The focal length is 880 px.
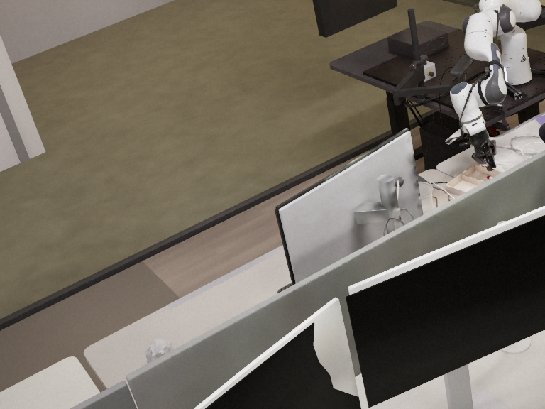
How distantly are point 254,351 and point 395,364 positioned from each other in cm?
43.7

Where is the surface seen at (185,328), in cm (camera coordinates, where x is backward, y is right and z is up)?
(-308.2, -30.4, -43.3)

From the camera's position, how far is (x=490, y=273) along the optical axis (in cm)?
220.2

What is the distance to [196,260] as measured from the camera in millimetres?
4772

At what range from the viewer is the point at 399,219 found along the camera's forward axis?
2.896 metres

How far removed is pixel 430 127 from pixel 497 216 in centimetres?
174.6

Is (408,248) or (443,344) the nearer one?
(443,344)

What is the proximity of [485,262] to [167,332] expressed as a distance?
130.9cm

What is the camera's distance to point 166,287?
15.134ft

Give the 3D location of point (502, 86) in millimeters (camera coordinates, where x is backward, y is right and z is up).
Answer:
(-3328, 866, 446)

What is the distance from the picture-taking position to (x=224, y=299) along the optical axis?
3.180 m

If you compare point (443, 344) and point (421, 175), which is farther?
point (421, 175)

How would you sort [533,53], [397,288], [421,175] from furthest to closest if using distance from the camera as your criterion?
1. [533,53]
2. [421,175]
3. [397,288]

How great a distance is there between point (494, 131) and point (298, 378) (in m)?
2.219

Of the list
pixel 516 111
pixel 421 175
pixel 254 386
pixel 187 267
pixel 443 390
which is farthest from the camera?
pixel 187 267

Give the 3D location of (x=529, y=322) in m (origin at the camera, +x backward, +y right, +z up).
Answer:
(-2.331, 0.680, -0.310)

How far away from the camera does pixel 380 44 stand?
480.6 cm

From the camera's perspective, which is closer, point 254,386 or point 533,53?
point 254,386

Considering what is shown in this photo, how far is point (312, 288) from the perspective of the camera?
249.4 centimetres

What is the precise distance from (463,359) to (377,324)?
31.3 centimetres

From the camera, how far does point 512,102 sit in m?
3.878

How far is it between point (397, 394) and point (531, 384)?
0.489 m

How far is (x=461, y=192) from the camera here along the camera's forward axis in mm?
3411
